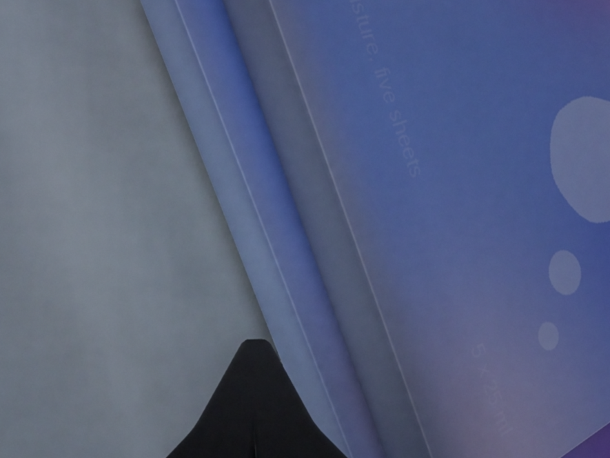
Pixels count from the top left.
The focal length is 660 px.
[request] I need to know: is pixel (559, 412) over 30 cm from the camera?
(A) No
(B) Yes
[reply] A
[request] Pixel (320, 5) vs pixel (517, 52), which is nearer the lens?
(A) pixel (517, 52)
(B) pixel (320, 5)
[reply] B
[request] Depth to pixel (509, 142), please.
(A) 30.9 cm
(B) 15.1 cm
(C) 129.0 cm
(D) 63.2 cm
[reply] B
